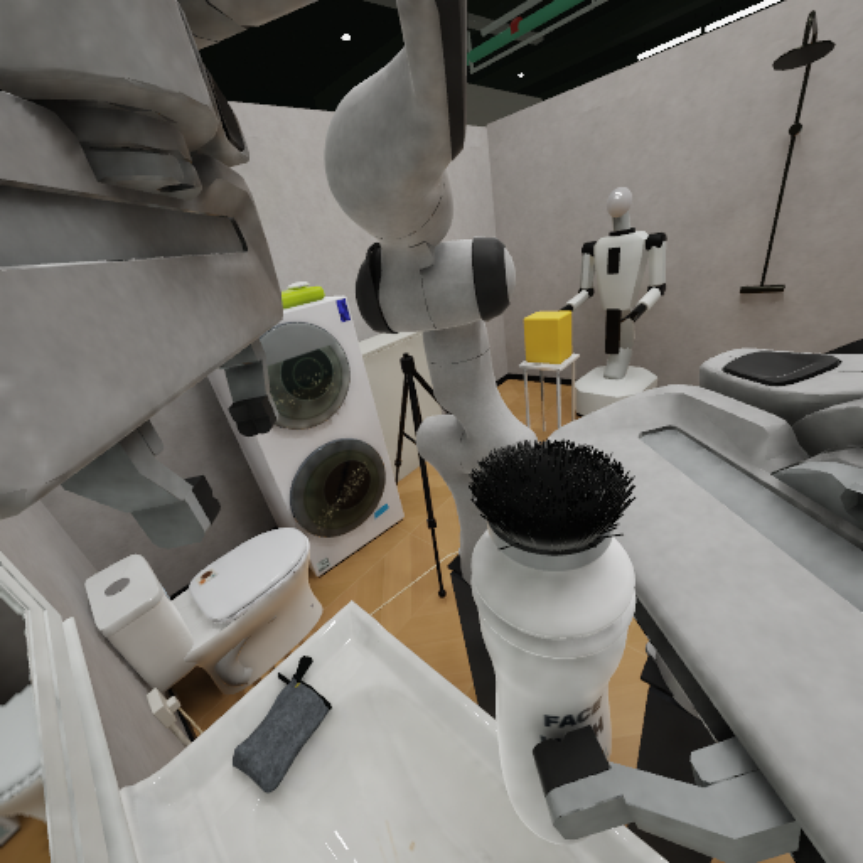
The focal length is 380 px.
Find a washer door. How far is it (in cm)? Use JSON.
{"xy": [317, 503], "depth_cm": 183.9}
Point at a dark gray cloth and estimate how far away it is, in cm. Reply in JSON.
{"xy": [267, 750], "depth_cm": 63.7}
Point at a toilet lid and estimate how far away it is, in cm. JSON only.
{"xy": [225, 597], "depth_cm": 142.2}
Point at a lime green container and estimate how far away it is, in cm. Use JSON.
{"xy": [289, 299], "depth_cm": 160.9}
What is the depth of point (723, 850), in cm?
7.9
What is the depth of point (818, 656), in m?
0.08
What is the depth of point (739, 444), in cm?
13.5
